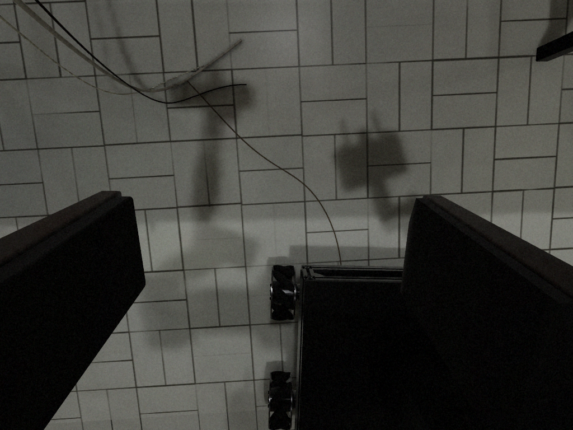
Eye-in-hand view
Operator: What's the depth of the power strip cable at pixel (84, 57) in this frame? Roughly is fine.
Robot: 54 centimetres.
Operator: Could you check which is nearer to the camera, the black charger cable at pixel (70, 34) or the point at (179, 307)?
Robot: The black charger cable at pixel (70, 34).
Operator: Estimate depth: the point at (126, 126). Roughly is fine.
Robot: 96 centimetres.
Operator: What is the depth value of the point at (359, 275)? Roughly is fine.
Robot: 88 centimetres.
Operator: how far away is the black charger cable at pixel (70, 34) from the power strip cable at pixel (84, 57)
Roughly is fine.
Robot: 6 centimetres.
Operator: Depth to the point at (440, 104), please. Roughly is fine.
Robot: 97 centimetres.
